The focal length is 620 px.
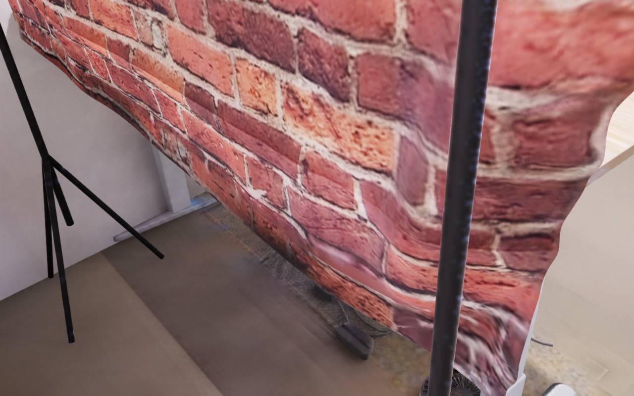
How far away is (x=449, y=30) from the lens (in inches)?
19.32

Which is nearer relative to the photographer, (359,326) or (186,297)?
(359,326)

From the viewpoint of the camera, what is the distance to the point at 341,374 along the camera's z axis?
171.7cm

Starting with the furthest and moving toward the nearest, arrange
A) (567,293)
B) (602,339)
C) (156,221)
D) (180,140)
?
(156,221)
(567,293)
(602,339)
(180,140)

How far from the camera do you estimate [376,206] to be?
0.669 m

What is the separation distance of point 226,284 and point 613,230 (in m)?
1.337

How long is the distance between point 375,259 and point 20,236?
1620mm

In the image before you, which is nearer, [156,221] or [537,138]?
[537,138]

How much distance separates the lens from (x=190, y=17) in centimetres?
84.4

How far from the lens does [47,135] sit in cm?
190.1

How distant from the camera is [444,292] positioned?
1.705 ft

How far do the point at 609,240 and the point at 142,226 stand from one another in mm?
1629

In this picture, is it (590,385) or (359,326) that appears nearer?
(590,385)

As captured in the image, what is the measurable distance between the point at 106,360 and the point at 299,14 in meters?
1.464

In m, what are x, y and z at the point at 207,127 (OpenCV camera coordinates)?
(-0.164, -0.105, 0.934)

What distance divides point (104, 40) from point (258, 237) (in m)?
1.176

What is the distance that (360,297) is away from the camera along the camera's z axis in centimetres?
78.8

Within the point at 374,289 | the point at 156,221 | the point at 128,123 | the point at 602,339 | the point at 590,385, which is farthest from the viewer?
the point at 156,221

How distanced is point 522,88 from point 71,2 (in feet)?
3.309

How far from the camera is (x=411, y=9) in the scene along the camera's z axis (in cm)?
53.5

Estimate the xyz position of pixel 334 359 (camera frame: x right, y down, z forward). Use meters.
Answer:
(0.048, 0.459, 1.760)

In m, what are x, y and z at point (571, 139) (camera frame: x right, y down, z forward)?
(0.184, -0.042, 0.449)

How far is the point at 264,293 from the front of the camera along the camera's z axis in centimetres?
198.6
